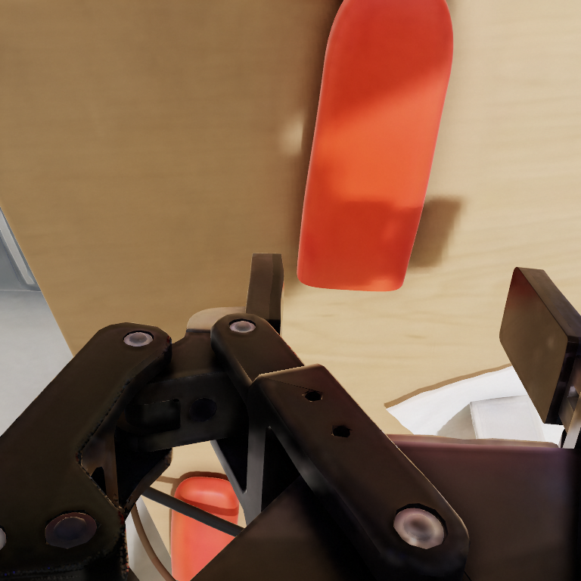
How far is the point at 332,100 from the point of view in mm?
192

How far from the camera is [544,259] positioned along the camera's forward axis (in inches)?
10.19

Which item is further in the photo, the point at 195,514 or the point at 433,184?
the point at 195,514

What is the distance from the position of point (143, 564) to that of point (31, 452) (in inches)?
30.85

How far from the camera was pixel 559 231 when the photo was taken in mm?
249

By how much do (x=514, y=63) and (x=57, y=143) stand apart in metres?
0.153

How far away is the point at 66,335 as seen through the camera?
300 millimetres

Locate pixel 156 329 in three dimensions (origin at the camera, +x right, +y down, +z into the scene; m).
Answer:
(-0.024, 0.007, 0.119)

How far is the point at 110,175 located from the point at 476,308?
0.159m

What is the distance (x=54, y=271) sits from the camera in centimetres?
27.2

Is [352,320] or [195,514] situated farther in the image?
[195,514]

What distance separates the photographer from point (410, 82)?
0.186m

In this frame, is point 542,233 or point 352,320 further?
point 352,320

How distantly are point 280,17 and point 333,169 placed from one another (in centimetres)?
4.7

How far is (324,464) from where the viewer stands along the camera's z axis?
8.3 centimetres

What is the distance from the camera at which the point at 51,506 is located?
7.9 centimetres

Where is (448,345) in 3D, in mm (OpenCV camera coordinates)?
(72, 25, 298)
